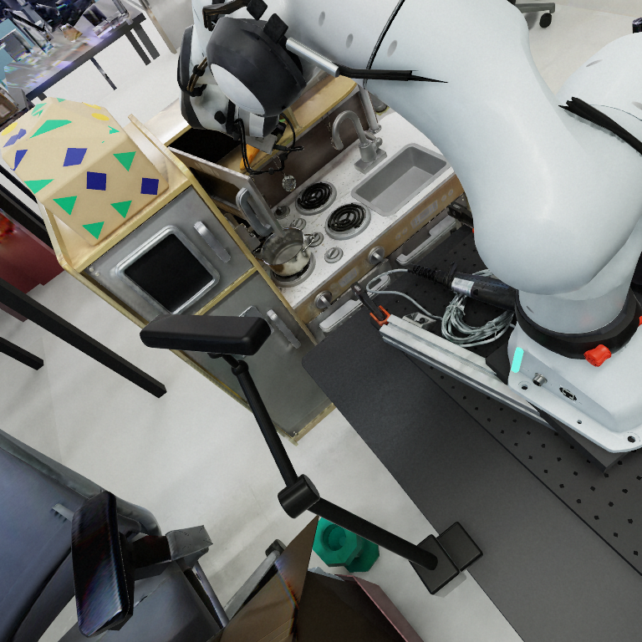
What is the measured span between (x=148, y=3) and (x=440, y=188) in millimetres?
2058

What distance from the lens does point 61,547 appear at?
0.833 m

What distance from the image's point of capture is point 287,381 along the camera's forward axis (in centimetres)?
132.7

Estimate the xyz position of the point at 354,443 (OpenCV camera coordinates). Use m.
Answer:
(0.111, 0.413, 1.493)

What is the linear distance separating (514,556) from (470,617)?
72.2cm

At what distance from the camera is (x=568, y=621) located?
53.0 centimetres

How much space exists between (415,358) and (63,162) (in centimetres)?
66.5

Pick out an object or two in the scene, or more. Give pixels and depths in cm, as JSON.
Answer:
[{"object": "grey cable", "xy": [474, 333], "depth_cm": 73.7}, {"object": "beige block", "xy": [81, 190], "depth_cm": 73.1}, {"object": "tap spout", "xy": [342, 116], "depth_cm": 119.1}, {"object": "toy appliance door", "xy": [164, 261], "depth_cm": 87.4}, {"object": "silver pot", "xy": [284, 252], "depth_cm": 124.1}]

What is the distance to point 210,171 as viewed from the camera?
2.955ft

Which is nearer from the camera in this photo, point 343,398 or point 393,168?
point 343,398

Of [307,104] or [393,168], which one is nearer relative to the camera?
[307,104]

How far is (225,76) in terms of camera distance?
0.437 m

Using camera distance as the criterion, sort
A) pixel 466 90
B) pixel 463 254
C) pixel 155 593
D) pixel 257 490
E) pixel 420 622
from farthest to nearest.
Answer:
1. pixel 257 490
2. pixel 420 622
3. pixel 155 593
4. pixel 463 254
5. pixel 466 90

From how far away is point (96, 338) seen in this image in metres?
2.300

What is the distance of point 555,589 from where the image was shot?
549mm

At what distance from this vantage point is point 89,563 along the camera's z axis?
2.426ft

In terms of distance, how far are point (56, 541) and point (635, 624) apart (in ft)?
2.985

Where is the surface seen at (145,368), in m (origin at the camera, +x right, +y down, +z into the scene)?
(-0.811, 0.219, 2.051)
